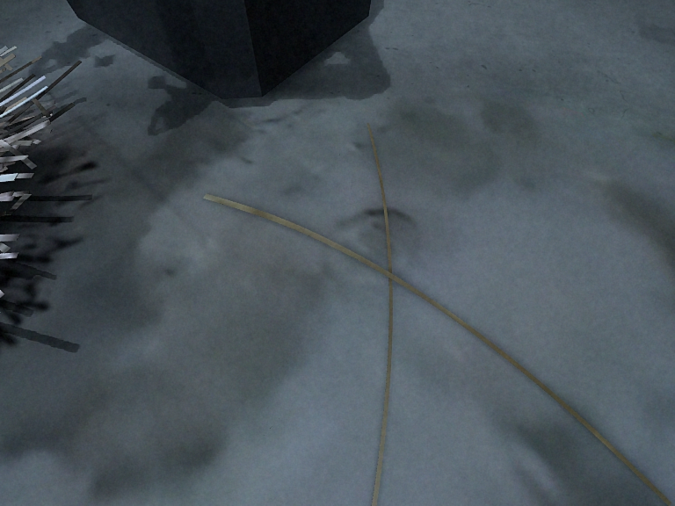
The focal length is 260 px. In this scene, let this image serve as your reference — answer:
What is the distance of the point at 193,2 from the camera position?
0.432 m

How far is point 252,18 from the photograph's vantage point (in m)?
0.472

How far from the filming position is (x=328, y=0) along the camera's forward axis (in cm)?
60.9

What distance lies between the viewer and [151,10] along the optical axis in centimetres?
49.5

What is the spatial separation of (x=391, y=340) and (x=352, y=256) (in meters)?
0.155

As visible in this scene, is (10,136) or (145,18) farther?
(145,18)

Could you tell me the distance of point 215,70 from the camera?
0.529 metres

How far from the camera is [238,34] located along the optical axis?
483 millimetres

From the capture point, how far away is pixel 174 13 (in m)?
0.469

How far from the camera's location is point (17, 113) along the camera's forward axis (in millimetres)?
475

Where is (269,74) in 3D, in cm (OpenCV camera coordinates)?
(-15.0, -39.4, 57.7)

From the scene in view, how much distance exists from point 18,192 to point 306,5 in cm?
64.0

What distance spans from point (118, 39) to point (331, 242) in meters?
0.736

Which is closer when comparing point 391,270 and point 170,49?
point 391,270

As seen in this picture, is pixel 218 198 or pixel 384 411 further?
pixel 218 198

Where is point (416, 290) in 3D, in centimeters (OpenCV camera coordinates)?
(13.6, 6.5, 45.4)

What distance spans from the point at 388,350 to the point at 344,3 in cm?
82.3
